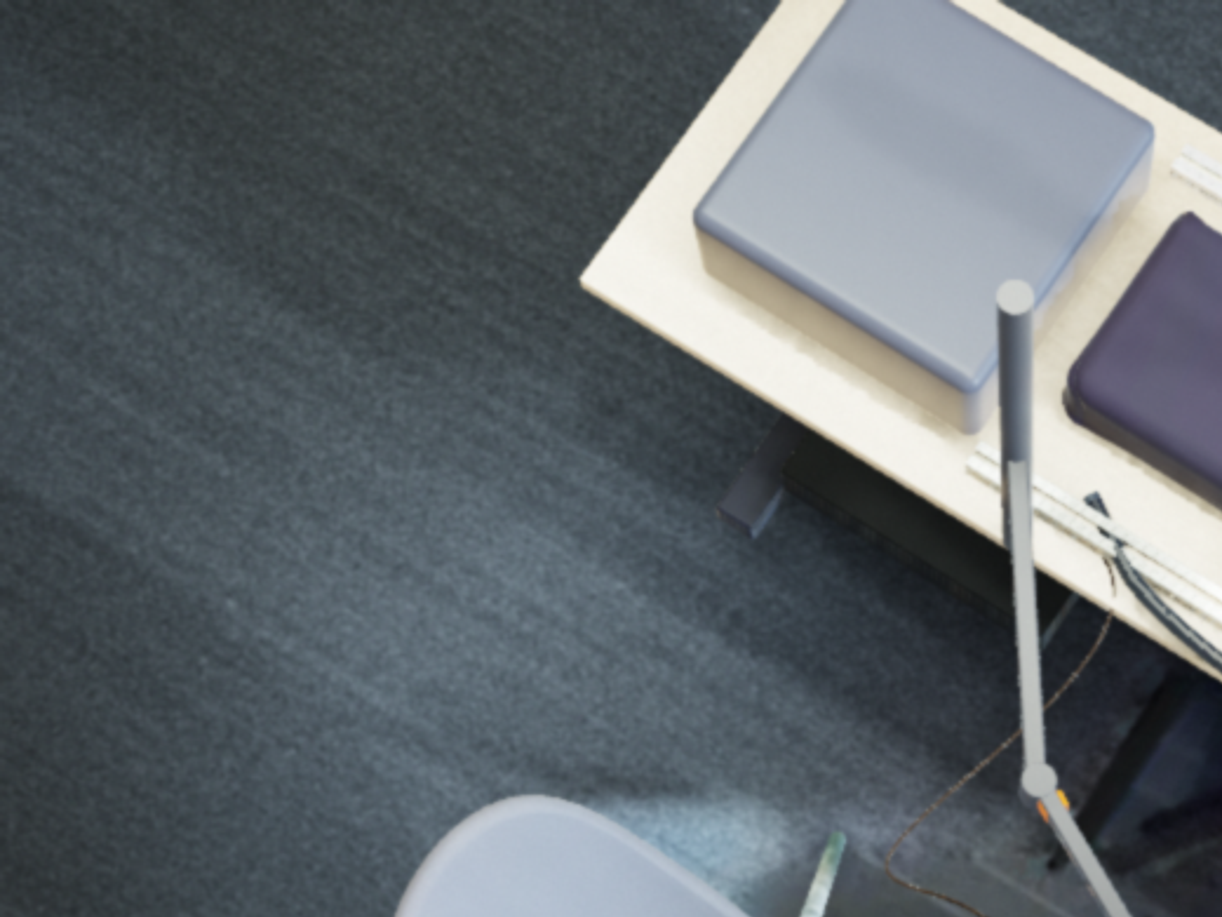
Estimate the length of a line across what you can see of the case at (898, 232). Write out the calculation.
Physical size ≈ 44.6 cm
Edge pixels: (825, 350), (1019, 42)
Size in pixels = √((1019 − 825)² + (350 − 42)²) = 364 px
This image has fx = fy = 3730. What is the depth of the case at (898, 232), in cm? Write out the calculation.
Distance = focal length × physical size / size in pixels = 3730 × 44.6 / 364 = 457.0 cm
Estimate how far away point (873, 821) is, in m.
5.449
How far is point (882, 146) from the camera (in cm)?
454.7
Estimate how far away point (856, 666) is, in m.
5.517
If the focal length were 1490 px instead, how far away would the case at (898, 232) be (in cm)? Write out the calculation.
Distance = focal length × physical size / size in pixels = 1490 × 44.6 / 364 = 182.6 cm
